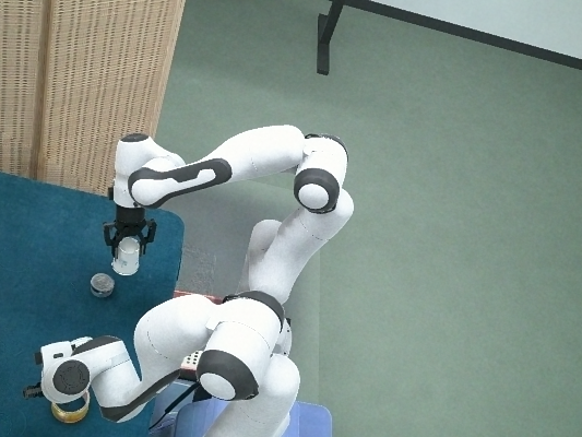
**Check if point [227, 329] is closer to camera than point [129, 205]. (Y/N)**
Y

**I'd like the distance from the camera to the yellow tape roll at [76, 414]. Answer in m.**
1.76

**Compared with point [273, 270], is point [294, 396] farther from the camera? (Y/N)**
N

**Distance, the yellow tape roll at [76, 414] to point [273, 270] in m?**
0.60

**Measure the straight-line distance from point [285, 401] to point [129, 205]. Answer in m.**
0.72

**Give me the range from the camera to point [259, 333]. Answer in m.**
1.26

